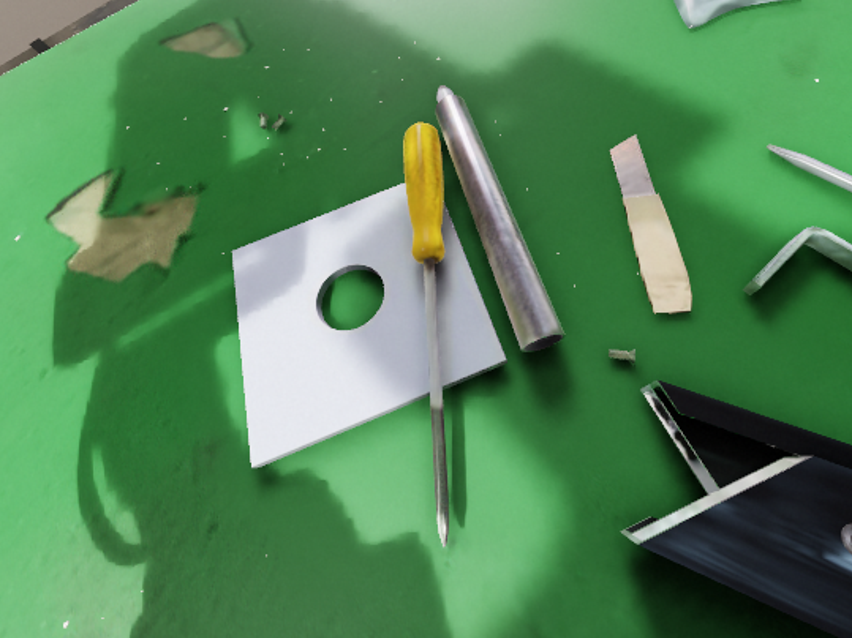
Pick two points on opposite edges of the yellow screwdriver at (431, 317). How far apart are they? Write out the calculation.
Real size ≈ 19.0 cm
Endpoints: (421, 123), (444, 546)
Apparent size = √((444 - 421)² + (546 - 123)²) = 424 px
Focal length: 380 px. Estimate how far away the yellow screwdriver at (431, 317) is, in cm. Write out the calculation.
Distance = focal length × real size / apparent size = 380 × 19.0 / 424 = 17.0 cm
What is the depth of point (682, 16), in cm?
25.2
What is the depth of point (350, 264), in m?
0.197
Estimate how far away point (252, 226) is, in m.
0.229
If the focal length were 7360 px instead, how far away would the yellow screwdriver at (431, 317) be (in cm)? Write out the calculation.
Distance = focal length × real size / apparent size = 7360 × 19.0 / 424 = 329.8 cm
